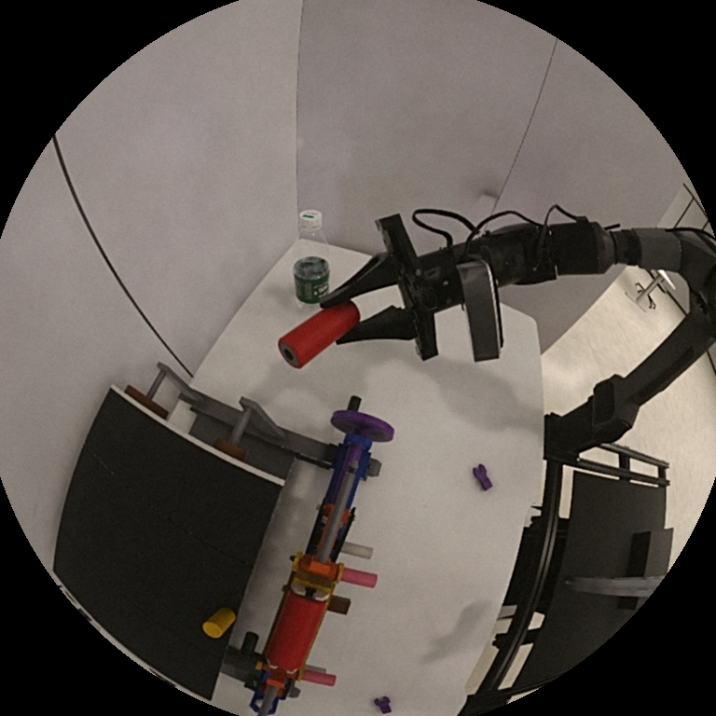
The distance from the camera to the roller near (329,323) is 21.2 centimetres.
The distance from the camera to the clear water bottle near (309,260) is 34.6 centimetres.
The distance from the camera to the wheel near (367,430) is 26.9 centimetres.
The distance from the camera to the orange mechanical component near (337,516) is 17.0 centimetres.
